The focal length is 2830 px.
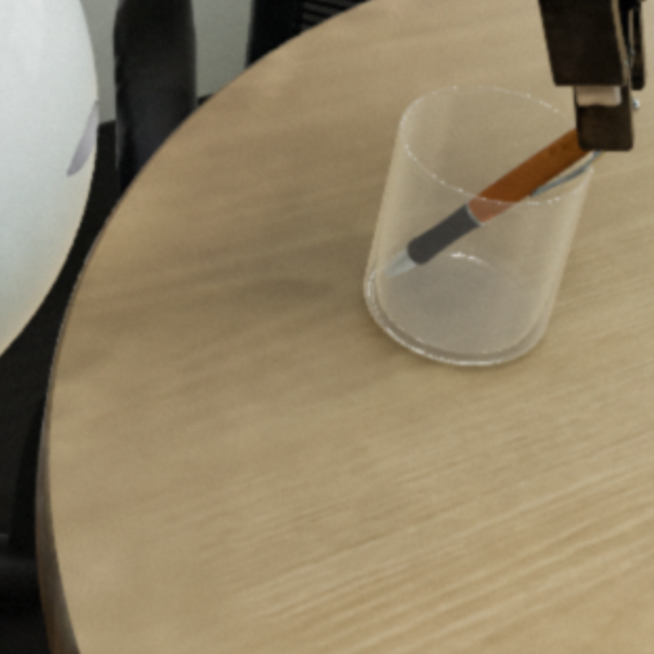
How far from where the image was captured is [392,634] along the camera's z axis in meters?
1.058

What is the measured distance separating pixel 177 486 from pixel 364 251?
18.0 cm

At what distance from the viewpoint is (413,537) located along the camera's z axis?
1100mm

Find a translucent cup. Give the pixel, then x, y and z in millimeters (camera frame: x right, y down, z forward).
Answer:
(432, 217), at (42, -44, 1139)

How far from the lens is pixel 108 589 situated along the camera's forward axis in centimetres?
105.0

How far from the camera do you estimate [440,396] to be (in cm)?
116.7

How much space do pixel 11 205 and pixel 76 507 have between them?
63.9 cm

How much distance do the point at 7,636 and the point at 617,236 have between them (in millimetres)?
869

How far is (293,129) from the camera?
1293 mm

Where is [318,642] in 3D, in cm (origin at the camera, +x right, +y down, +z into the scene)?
(-0.3, 11.6, 104.8)

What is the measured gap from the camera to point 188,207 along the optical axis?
48.65 inches

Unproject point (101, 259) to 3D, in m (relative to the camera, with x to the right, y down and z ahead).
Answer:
(-0.095, -0.028, 1.198)

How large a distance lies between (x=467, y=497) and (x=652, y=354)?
135mm

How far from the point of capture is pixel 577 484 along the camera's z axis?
3.741ft

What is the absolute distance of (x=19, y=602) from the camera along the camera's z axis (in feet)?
6.654
